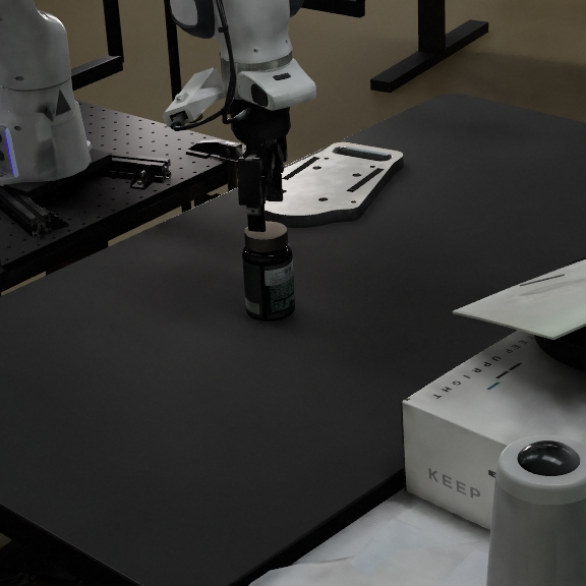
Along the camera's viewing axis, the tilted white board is 5.6 ft out.
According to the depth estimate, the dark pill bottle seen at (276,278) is 6.8 ft from the camera.
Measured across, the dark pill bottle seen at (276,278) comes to 0.2 ft.
